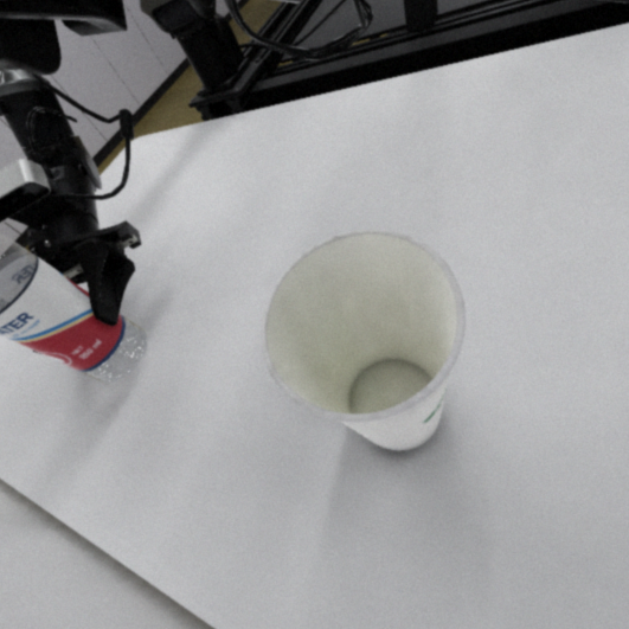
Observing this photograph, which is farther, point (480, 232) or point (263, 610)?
point (480, 232)

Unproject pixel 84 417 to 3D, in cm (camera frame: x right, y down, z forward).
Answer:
(-21.9, 9.6, 31.9)

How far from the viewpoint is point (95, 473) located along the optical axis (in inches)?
11.17

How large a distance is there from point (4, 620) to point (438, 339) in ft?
0.79

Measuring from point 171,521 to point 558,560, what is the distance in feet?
0.74

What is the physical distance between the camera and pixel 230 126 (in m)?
0.56

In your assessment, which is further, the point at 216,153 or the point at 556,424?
the point at 216,153

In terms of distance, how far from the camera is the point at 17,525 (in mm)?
264

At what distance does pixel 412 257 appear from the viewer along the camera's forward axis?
0.16 meters

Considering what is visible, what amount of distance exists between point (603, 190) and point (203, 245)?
1.240 feet

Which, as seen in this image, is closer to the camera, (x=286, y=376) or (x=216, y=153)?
(x=286, y=376)

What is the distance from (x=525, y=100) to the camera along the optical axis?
1.166 feet

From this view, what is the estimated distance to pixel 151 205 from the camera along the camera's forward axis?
19.79 inches

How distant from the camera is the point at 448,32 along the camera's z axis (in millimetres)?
468

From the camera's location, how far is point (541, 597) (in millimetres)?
176

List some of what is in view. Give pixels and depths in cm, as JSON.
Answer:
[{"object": "white paper cup", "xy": [380, 327], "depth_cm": 21.8}]

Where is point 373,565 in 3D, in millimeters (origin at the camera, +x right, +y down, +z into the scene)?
(30, 133, 199)

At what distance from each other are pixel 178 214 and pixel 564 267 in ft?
1.42
